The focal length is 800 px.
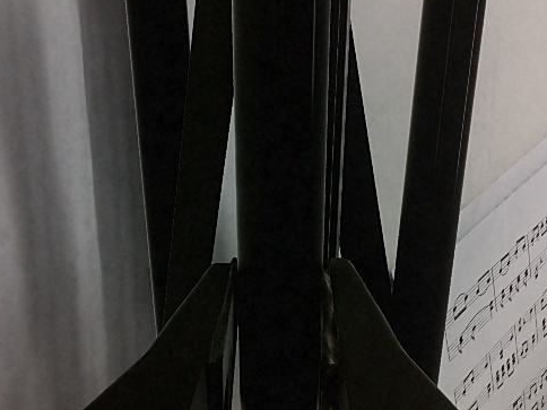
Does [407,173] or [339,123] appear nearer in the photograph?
[339,123]

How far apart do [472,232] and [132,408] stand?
253 mm

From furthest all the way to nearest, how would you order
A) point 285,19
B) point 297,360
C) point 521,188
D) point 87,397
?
point 521,188, point 87,397, point 297,360, point 285,19

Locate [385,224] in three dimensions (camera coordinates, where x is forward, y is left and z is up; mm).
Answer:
(289, -40, -7)

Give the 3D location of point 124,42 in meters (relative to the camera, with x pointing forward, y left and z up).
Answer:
(0.199, 0.037, 0.040)

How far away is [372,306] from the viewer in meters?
0.111

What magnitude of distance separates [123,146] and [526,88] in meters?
0.198

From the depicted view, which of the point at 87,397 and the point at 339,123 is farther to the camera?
the point at 87,397

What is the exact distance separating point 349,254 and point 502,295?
189 millimetres

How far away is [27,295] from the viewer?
195 mm

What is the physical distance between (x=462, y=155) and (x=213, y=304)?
8.1cm

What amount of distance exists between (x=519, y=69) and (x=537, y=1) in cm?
2.9

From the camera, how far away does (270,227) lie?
0.113 meters

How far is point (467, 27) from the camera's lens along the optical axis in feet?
0.534

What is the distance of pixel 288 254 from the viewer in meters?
0.115

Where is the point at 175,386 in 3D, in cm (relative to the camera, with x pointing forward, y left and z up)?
(9.1, 1.1, -2.1)

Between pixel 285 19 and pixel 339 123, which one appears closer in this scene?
pixel 285 19

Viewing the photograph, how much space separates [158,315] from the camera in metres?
0.191

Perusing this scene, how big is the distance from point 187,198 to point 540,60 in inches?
8.87

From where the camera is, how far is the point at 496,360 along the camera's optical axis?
0.359 metres

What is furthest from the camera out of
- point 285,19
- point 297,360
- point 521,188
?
point 521,188

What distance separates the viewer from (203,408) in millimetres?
98

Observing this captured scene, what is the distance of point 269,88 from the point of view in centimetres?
10.5
